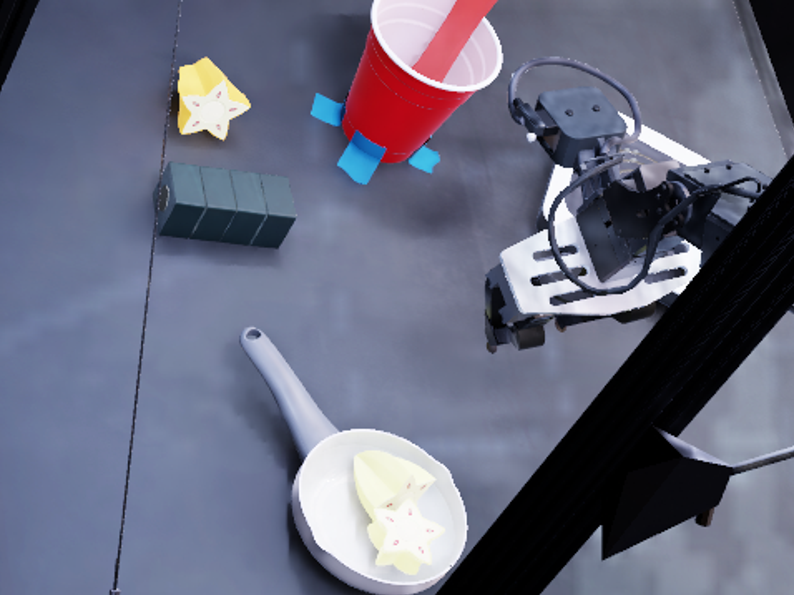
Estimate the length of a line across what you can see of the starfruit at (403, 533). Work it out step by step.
Real size ≈ 4.0 cm
Endpoints: (393, 563), (415, 504)
Size in the image = √((415 - 393)² + (563 - 504)²) = 63 px
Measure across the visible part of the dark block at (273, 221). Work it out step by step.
Real size ≈ 4.9 cm
Endpoints: (270, 247), (280, 176)
Size in the image = √((280 - 270)² + (247 - 176)²) = 72 px
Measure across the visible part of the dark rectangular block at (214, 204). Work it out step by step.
Real size ≈ 5.0 cm
Endpoints: (210, 240), (220, 167)
Size in the image = √((220 - 210)² + (240 - 167)²) = 74 px
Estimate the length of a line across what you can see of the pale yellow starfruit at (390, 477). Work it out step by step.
Real size ≈ 4.3 cm
Endpoints: (357, 491), (418, 466)
Size in the image = √((418 - 357)² + (491 - 466)²) = 66 px
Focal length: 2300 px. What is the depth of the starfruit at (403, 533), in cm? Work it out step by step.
Distance from the camera = focal length · real size / size in the image = 2300 · 4.0 / 63 = 146.0 cm
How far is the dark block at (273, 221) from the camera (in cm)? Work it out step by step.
Distance from the camera = focal length · real size / size in the image = 2300 · 4.9 / 72 = 156.5 cm
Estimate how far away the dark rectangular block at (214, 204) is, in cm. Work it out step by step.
Distance from the camera = focal length · real size / size in the image = 2300 · 5.0 / 74 = 155.4 cm
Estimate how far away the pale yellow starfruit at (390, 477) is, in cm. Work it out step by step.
Distance from the camera = focal length · real size / size in the image = 2300 · 4.3 / 66 = 149.8 cm
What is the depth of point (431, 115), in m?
1.637
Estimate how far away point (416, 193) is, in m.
1.687
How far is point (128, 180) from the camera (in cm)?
157.1
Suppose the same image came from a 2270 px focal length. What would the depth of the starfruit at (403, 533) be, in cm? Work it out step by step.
Distance from the camera = focal length · real size / size in the image = 2270 · 4.0 / 63 = 144.1 cm
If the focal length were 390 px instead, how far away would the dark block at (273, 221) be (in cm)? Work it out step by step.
Distance from the camera = focal length · real size / size in the image = 390 · 4.9 / 72 = 26.5 cm
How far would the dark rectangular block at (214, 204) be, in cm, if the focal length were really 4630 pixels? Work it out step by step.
Distance from the camera = focal length · real size / size in the image = 4630 · 5.0 / 74 = 312.8 cm
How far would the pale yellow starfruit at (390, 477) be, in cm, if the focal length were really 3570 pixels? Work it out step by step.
Distance from the camera = focal length · real size / size in the image = 3570 · 4.3 / 66 = 232.6 cm
